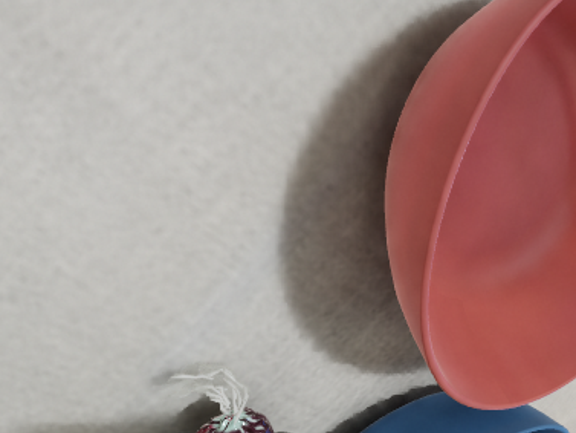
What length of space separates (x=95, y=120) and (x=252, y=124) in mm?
37

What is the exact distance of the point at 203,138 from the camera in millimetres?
117

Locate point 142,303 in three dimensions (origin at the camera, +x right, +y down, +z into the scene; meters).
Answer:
(-0.038, 0.023, 0.129)

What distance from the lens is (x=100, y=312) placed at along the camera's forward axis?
0.410 feet

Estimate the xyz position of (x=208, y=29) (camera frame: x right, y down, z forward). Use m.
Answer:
(-0.017, -0.041, 0.107)

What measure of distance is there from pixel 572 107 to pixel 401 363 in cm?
10.9

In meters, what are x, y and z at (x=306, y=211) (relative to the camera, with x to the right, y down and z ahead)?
(0.005, -0.001, 0.136)

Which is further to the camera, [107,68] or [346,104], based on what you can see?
[346,104]

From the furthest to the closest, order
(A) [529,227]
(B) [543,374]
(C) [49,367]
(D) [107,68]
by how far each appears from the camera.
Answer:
(A) [529,227], (B) [543,374], (C) [49,367], (D) [107,68]

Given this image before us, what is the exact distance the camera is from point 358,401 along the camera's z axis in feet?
0.588

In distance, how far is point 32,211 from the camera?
0.108 meters

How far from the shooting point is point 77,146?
0.106 metres

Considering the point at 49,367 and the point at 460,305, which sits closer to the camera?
the point at 49,367

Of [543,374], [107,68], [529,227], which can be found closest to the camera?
[107,68]

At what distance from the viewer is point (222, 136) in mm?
119

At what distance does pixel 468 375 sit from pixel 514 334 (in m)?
0.034

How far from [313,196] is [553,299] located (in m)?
0.100

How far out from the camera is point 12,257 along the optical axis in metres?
0.110

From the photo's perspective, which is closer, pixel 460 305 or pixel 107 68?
pixel 107 68

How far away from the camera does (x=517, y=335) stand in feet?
0.521

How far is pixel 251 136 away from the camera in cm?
12.1

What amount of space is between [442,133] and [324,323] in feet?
0.268

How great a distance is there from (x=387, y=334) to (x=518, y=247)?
0.187 ft
